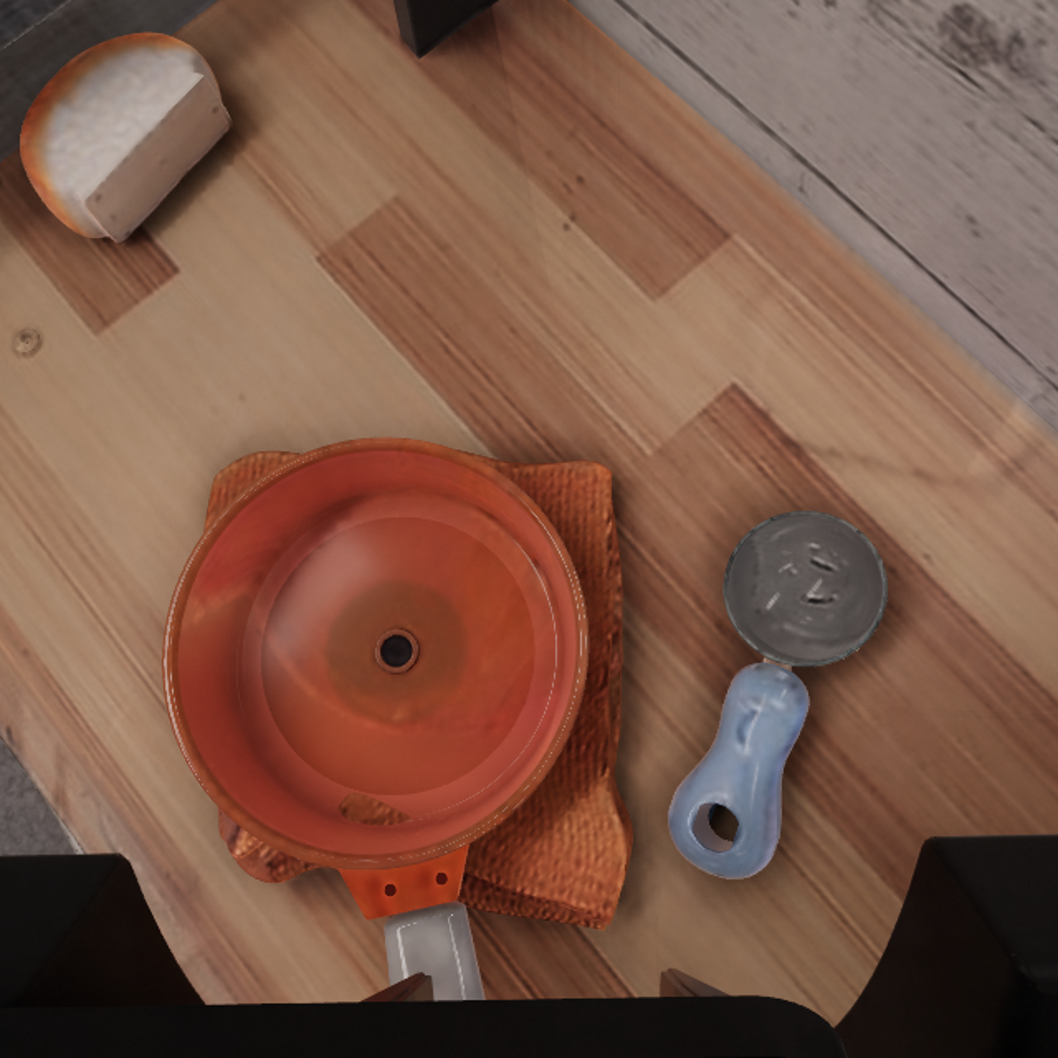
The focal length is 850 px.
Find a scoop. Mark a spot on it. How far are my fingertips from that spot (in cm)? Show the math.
Where the fingertips would meet: pixel (546, 992), depth ~ 14.8 cm
Scoop: pixel (814, 569), depth ~ 20.9 cm
Ahead = object depth - fingertip depth = 20.9 - 14.8 = 6.1 cm
Right of the fingertips ~ 6.7 cm
Down from the fingertips ~ -7.1 cm
Straight-line distance = sqrt(ahead**2 + right**2 + down**2) = sqrt(6.1**2 + 6.7**2 + (-7.1)**2) = 11.5 cm
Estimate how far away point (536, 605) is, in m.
0.204
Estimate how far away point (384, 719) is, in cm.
20.0
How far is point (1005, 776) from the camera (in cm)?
20.0
